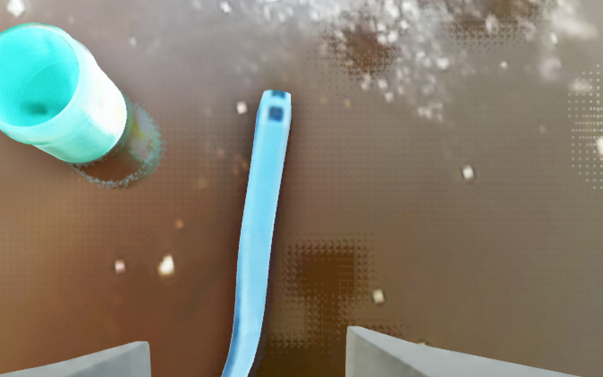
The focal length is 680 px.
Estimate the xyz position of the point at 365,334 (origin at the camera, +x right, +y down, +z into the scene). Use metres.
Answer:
(0.011, 0.025, 0.117)

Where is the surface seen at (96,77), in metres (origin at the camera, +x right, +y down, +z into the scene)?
(-0.061, -0.033, 0.201)

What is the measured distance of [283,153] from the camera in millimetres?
223

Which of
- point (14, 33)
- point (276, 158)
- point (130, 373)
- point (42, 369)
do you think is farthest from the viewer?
point (276, 158)

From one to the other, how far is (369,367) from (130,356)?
0.139ft

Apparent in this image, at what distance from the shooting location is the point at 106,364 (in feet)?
0.344

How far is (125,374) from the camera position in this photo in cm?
11.5

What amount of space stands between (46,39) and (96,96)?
0.080ft

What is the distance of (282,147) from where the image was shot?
223 mm

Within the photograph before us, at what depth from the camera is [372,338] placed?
111 mm

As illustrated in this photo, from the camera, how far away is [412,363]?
0.267 feet

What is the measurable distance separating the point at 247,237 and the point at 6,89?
0.088 metres

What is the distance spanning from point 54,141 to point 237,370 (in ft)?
0.284

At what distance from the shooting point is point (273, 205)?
0.217 meters

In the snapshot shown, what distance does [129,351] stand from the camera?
0.118 m

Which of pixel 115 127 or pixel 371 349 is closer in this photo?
pixel 371 349

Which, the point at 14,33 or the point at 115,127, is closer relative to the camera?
the point at 14,33
